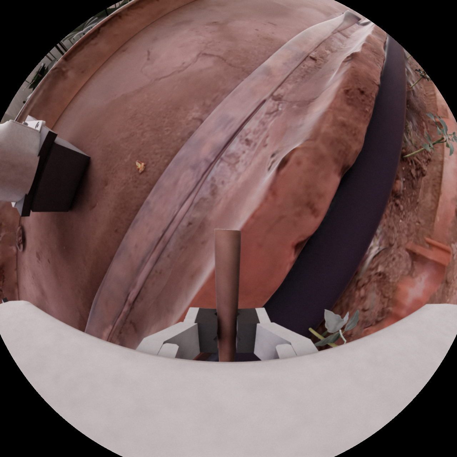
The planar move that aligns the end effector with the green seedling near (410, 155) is 31 cm to the right and 17 cm up.
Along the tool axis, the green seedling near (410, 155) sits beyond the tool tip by 8 cm.
